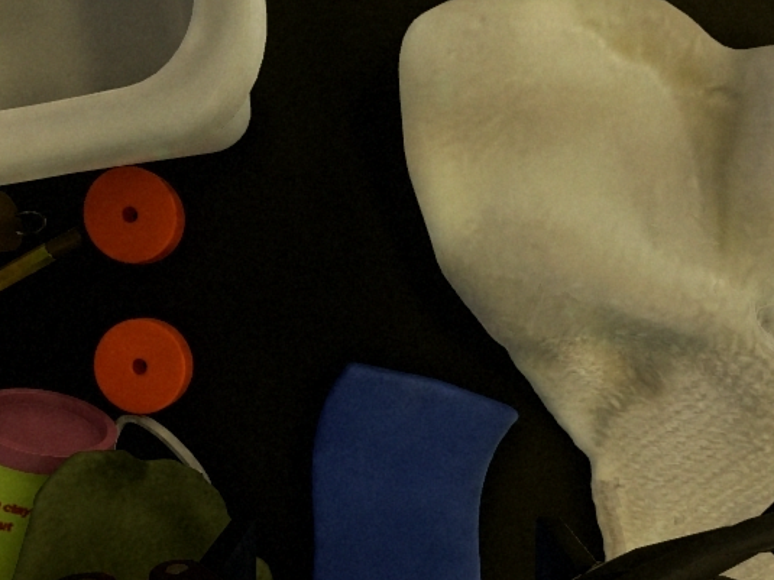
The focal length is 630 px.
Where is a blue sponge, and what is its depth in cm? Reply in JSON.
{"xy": [400, 506], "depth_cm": 23.1}
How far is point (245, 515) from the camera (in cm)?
24.8
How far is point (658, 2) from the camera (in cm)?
21.5
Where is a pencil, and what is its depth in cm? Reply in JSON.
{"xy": [39, 261], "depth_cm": 23.4}
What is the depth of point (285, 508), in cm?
24.8
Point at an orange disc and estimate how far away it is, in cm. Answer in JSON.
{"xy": [113, 223], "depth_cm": 23.0}
